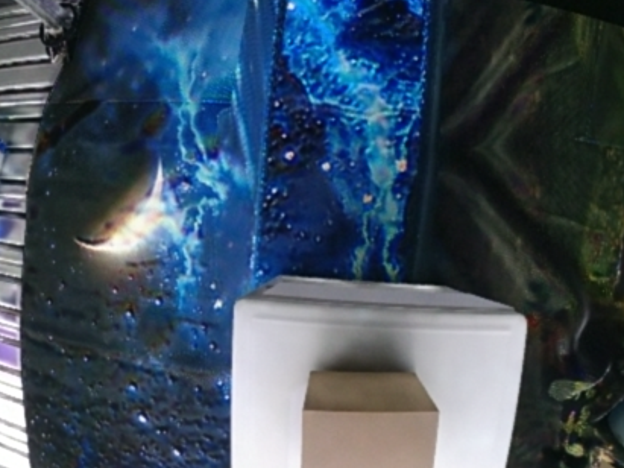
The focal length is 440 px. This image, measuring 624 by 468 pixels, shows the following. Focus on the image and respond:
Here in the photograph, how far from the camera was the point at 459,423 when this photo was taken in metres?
0.23

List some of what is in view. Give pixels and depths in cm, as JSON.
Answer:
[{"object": "light brown block", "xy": [390, 426], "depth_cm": 17.0}]

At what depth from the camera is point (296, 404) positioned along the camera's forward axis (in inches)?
9.14

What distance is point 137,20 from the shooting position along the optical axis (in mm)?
450

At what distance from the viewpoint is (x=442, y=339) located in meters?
0.23

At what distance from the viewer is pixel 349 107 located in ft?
1.42

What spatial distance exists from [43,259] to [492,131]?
0.53m

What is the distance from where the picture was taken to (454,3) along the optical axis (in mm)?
430

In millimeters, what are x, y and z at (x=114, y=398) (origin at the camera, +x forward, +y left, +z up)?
(440, 226, -188)

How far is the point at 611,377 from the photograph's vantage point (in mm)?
384

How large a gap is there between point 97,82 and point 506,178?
473 millimetres

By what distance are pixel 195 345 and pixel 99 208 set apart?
7.22 inches

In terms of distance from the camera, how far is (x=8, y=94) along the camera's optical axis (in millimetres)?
460

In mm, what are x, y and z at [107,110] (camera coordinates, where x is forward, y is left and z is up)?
(448, 236, 140)

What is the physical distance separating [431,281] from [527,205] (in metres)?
0.13

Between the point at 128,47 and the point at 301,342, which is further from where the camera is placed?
the point at 128,47

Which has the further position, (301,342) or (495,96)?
(495,96)

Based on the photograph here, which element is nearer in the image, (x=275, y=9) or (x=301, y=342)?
(x=301, y=342)
